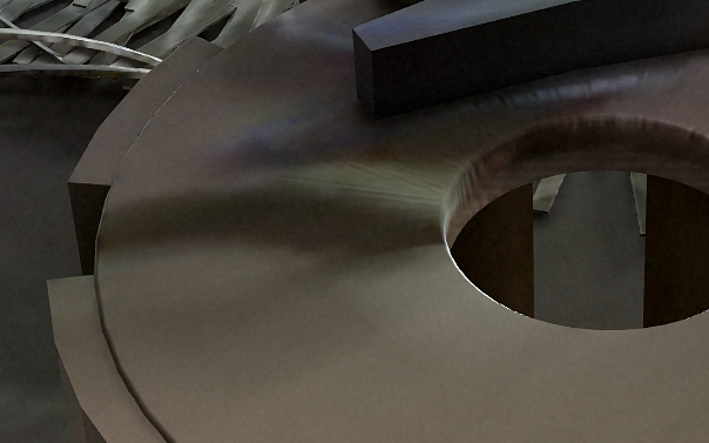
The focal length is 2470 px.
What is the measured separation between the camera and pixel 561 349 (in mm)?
398

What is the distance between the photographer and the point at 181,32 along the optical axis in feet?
2.486

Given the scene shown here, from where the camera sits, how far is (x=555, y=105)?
0.448 m

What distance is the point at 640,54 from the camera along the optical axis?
1.497 feet

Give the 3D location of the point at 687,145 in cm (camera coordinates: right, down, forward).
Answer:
(6.0, -1.4, 44.2)

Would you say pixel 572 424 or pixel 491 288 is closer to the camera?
pixel 572 424

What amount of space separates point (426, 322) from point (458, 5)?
7.0cm

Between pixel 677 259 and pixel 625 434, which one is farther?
pixel 677 259

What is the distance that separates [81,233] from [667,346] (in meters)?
0.113

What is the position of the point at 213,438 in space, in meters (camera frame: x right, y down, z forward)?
(-0.022, 0.034, 0.386)

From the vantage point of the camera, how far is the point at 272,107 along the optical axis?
45.2 centimetres

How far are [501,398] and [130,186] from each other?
86mm

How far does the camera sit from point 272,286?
0.414 metres

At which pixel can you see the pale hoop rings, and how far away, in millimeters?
(134, 73), 738 millimeters

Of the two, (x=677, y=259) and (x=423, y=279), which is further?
(x=677, y=259)

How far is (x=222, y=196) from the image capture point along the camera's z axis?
43.3 cm

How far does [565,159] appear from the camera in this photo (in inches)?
17.71
